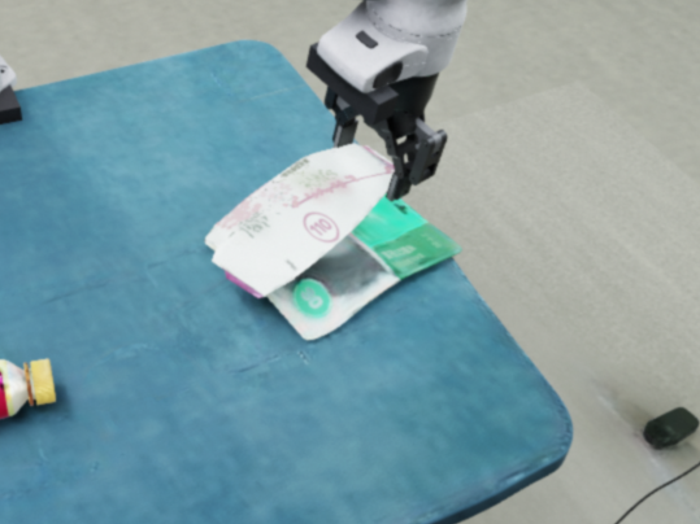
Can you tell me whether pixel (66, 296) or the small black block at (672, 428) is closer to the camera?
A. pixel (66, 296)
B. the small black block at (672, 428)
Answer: A
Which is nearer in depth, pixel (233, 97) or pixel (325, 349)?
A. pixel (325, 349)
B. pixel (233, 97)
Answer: A
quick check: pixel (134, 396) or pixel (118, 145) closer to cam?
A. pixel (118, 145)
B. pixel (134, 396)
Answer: B
